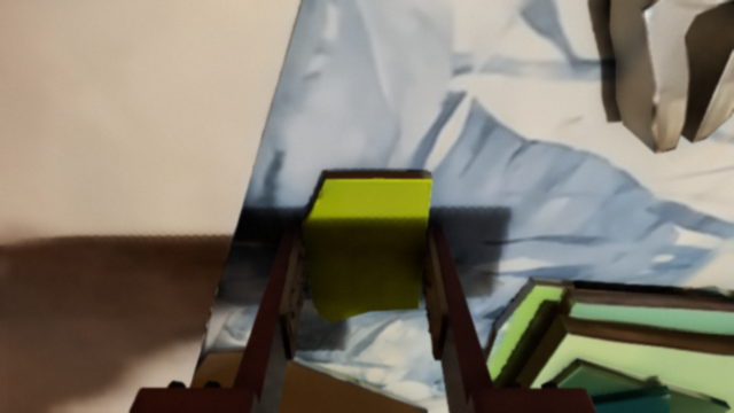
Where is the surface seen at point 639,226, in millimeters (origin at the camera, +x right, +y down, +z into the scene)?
(98, 7, 155)

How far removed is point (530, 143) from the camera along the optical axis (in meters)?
0.135

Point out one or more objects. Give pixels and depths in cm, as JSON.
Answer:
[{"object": "large pale green tile", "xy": [615, 345], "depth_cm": 16.0}, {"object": "yellow-green tile", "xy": [348, 216], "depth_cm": 14.3}, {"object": "large mint tile", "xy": [617, 305], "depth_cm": 16.1}]

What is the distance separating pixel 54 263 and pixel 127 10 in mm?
92

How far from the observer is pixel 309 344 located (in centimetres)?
19.4

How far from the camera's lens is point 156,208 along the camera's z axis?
0.130 m

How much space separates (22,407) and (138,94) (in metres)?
0.177

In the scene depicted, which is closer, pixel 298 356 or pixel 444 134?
pixel 444 134

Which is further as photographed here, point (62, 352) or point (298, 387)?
point (298, 387)

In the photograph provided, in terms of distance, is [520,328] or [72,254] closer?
[72,254]

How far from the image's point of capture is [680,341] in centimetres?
16.5

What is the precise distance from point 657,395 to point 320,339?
0.448 ft

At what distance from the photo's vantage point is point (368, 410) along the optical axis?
220mm

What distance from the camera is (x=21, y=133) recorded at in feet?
0.378

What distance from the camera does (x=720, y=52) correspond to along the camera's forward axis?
0.333 ft

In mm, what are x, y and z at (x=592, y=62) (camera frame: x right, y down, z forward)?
(63, -40, 120)

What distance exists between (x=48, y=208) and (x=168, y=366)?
0.270 ft

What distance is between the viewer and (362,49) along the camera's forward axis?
0.117 m
